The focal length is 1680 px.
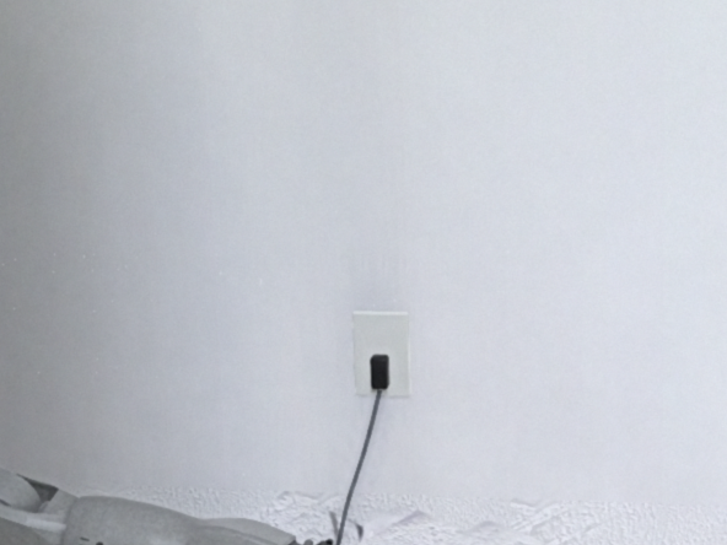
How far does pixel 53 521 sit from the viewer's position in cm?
212.8

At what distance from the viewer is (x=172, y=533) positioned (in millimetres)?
2103

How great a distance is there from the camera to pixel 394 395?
2.24 meters

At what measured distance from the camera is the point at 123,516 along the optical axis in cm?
211.7
